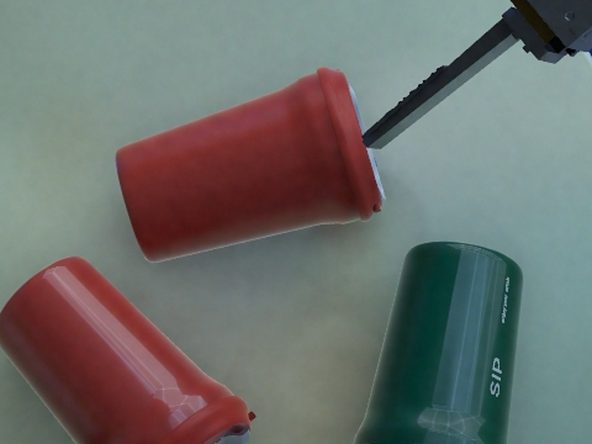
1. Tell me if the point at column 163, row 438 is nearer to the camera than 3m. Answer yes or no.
yes
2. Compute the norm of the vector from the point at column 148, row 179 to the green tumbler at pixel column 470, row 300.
0.19m
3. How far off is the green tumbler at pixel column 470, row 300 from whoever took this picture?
1.38m
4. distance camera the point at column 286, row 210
1.40m
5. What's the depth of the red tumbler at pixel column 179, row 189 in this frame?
1.39m
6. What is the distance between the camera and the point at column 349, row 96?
1.39m
